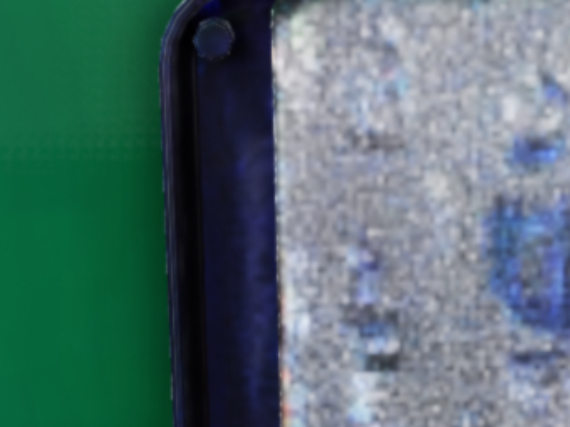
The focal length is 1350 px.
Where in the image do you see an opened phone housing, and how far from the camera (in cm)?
[424, 288], 13.1 cm

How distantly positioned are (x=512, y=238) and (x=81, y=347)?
0.046m

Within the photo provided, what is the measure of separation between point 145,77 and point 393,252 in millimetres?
30

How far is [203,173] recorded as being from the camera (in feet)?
0.434

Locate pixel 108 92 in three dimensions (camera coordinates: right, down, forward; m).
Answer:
(-0.018, -0.012, 0.135)

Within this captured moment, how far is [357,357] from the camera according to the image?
133mm

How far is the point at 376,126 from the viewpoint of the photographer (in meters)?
0.127

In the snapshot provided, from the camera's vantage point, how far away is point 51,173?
137mm

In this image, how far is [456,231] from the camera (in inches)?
5.11

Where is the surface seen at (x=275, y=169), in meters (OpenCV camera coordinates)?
(-0.001, -0.004, 0.128)

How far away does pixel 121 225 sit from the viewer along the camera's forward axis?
13.9 centimetres

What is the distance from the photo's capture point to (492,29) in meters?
0.125

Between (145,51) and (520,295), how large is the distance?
0.145 feet

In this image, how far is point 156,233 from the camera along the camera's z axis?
0.456 feet
